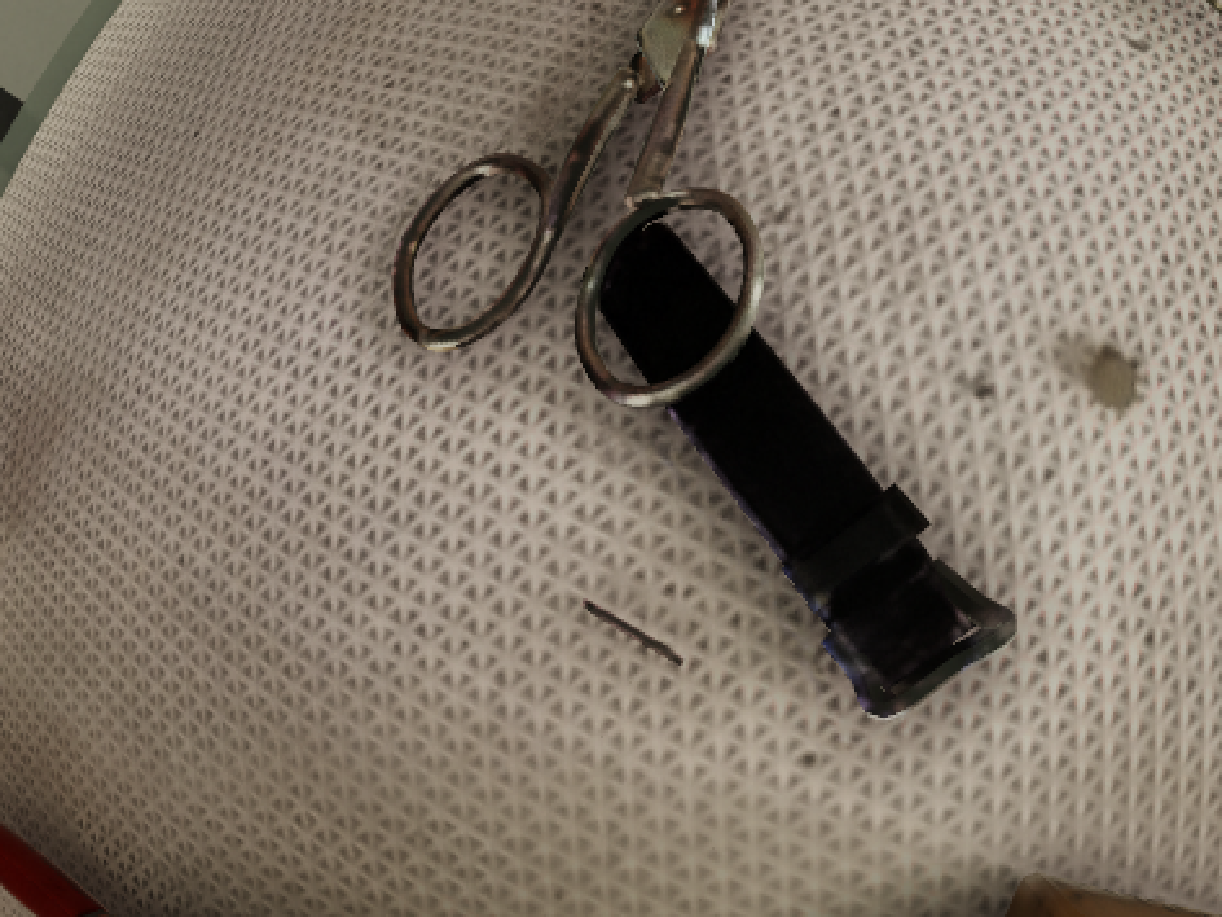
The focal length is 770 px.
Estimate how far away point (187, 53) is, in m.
0.111
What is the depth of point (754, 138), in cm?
9.1
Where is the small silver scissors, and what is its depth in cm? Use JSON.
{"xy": [705, 3], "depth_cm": 8.9}
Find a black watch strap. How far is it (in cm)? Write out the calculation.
Pixel: (884, 589)
Edge pixels: (693, 394), (953, 678)
Apparent size = sqrt((953 - 693)^2 + (678 - 394)^2) = 385 px
Actual size: about 4.0 cm
Distance from the camera = focal length * actual size / apparent size = 770 * 4.0 / 385 = 8.0 cm
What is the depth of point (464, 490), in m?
0.090
